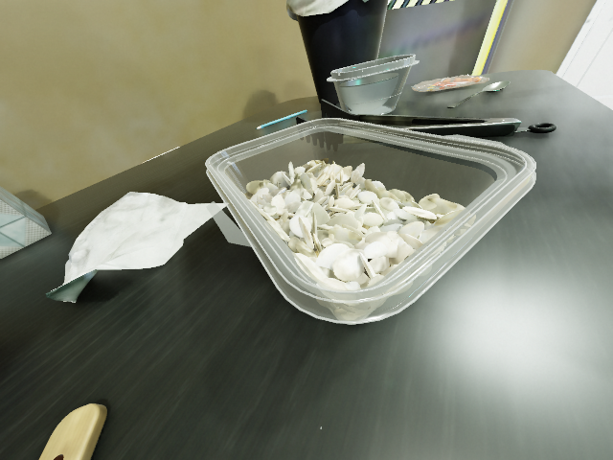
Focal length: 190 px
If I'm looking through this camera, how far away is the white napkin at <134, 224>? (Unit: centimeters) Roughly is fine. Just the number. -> 22
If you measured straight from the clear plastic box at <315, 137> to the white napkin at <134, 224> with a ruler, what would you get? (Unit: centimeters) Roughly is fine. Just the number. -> 24
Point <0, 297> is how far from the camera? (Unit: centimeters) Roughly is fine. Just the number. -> 18
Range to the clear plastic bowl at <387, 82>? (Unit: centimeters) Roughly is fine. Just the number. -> 35
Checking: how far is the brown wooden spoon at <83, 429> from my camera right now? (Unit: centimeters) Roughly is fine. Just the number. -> 9
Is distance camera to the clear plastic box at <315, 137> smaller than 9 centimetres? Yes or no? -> no
